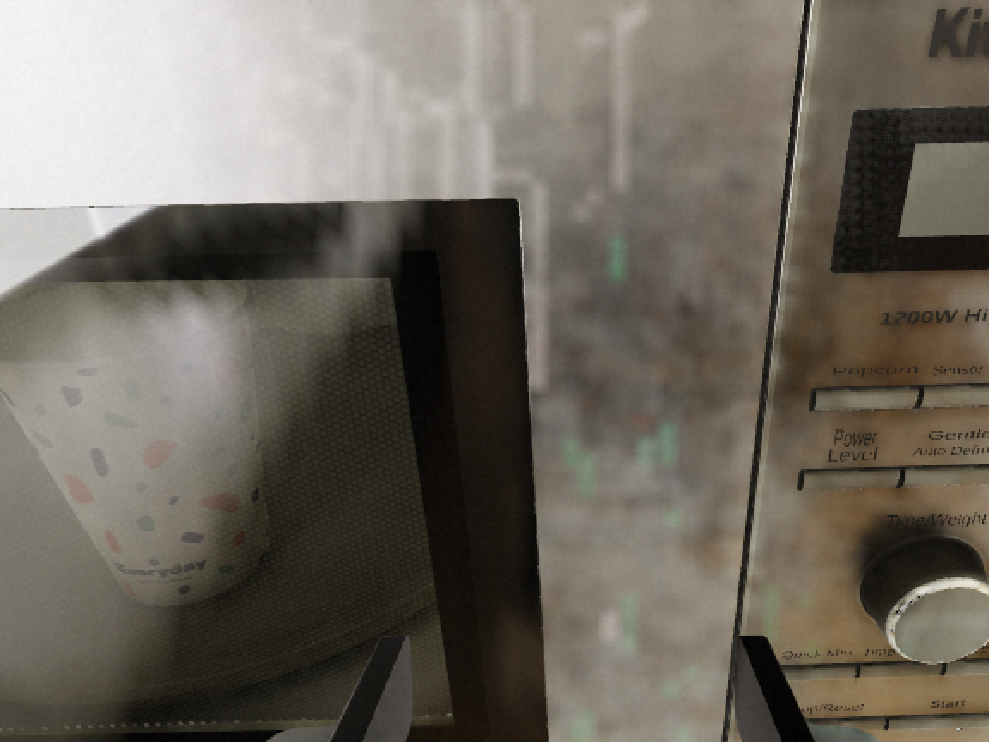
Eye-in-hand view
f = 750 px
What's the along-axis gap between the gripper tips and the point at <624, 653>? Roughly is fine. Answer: 2 centimetres or so.
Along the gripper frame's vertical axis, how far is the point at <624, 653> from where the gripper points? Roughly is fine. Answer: Move 1 centimetre down.
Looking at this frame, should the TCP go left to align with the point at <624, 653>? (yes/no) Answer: No.
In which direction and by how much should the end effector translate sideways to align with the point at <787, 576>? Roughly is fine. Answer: Roughly 5 centimetres right for the point at <787, 576>.
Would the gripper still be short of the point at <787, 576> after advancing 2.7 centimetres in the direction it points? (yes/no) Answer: No.
